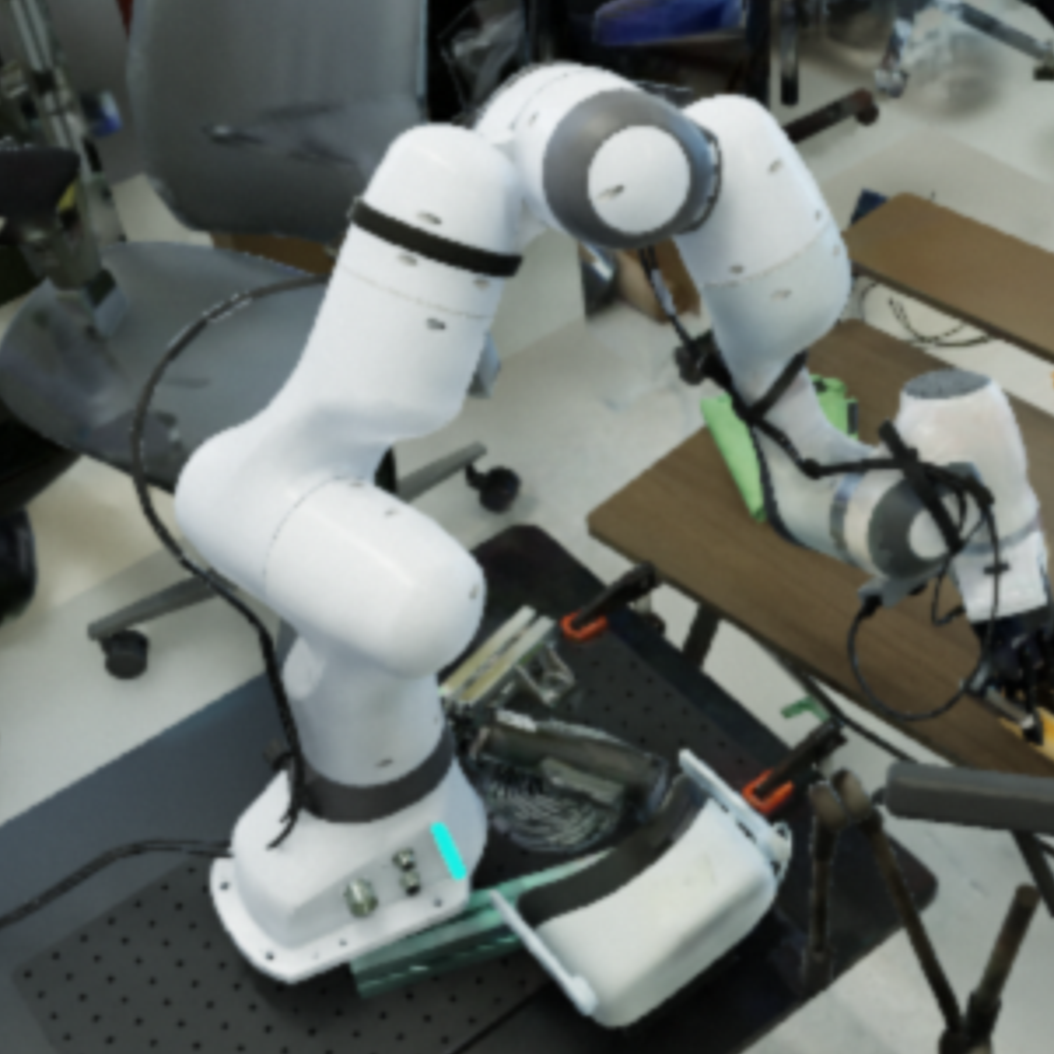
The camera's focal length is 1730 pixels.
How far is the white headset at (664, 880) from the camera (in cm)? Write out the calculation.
True size ≈ 19.7 cm
Edge pixels: (546, 969), (755, 812)
Size in the image = √((755 - 546)² + (969 - 812)²) = 261 px
Depth = focal length · true size / size in the image = 1730 · 19.7 / 261 = 130.6 cm
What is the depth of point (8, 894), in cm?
148.8
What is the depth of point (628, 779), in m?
1.470
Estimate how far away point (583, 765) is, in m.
1.484
